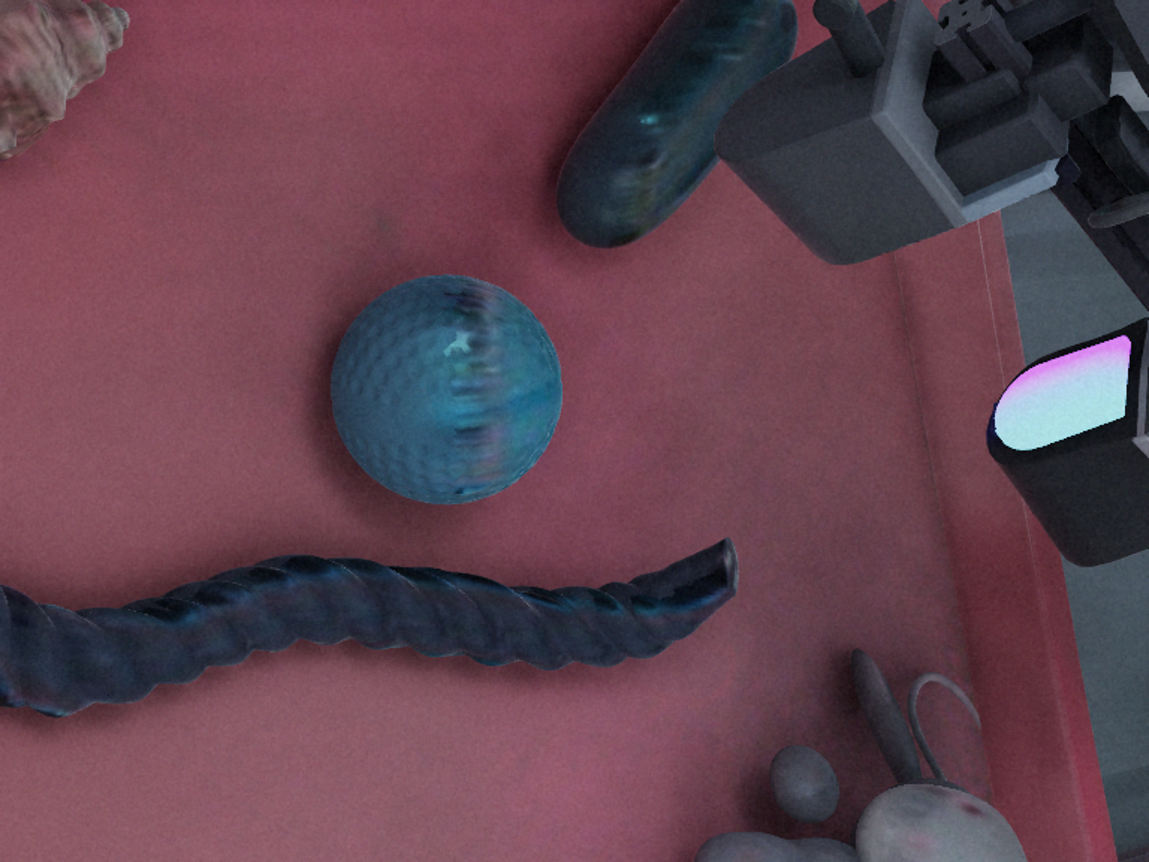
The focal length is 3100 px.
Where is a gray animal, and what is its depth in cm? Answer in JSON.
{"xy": [952, 816], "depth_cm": 59.2}
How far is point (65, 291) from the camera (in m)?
0.535
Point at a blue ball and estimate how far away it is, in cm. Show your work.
Pixel: (434, 401)
Edges: (331, 389), (562, 389)
Apparent size = 562 - 331 = 231 px
Physical size: about 4.1 cm
Depth = focal length * physical size / apparent size = 3100 * 4.1 / 231 = 55.0 cm
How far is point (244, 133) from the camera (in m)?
0.562
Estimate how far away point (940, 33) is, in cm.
46.2
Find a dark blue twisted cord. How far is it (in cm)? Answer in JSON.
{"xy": [207, 617], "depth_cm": 52.7}
